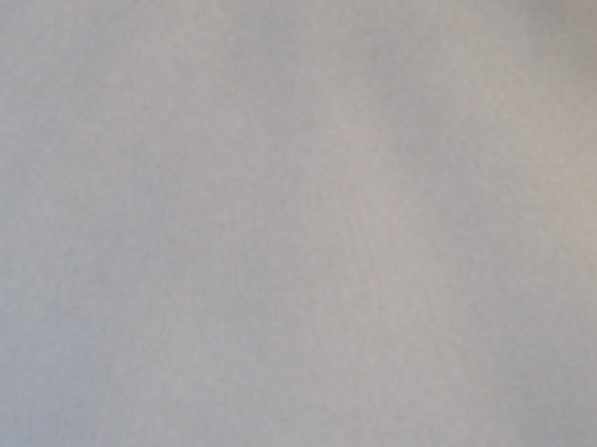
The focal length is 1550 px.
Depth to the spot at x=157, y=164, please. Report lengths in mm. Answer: 905
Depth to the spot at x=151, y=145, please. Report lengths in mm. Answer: 907
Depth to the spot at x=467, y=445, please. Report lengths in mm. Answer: 853
